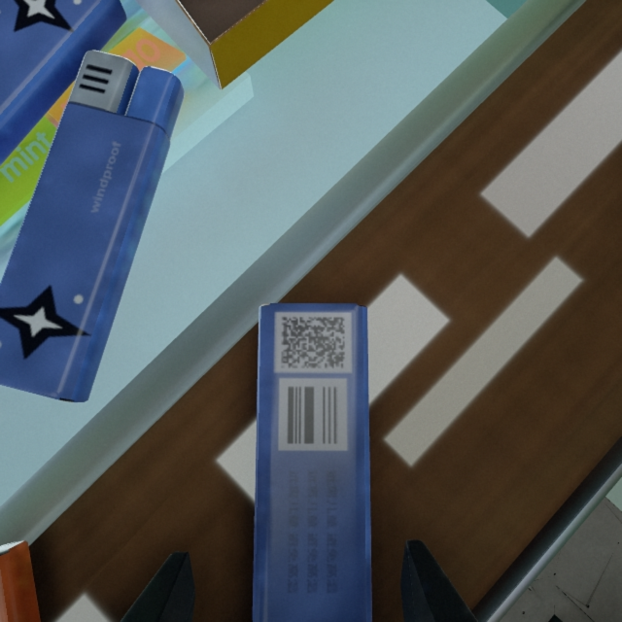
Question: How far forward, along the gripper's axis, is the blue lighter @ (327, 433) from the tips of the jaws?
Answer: 0.017 m

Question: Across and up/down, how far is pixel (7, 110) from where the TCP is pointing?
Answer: 0.070 m to the left / 0.079 m up

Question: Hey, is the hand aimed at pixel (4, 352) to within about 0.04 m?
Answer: nope

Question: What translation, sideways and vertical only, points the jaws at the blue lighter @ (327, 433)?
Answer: 0.006 m to the right / 0.019 m up

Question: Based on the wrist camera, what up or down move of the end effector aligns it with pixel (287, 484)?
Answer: 0.011 m up

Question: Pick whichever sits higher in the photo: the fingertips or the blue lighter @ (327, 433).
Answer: the blue lighter @ (327, 433)

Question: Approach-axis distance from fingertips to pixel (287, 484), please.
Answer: 0.011 m

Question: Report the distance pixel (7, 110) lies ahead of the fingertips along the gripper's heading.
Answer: 0.063 m

